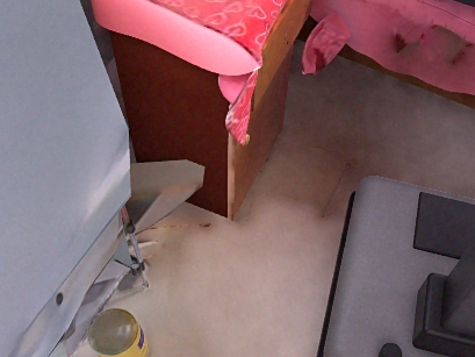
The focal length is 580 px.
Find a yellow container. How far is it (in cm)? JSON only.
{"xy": [113, 340], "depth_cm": 112.8}
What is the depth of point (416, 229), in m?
1.256
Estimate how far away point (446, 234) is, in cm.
125.6
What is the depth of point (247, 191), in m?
1.486
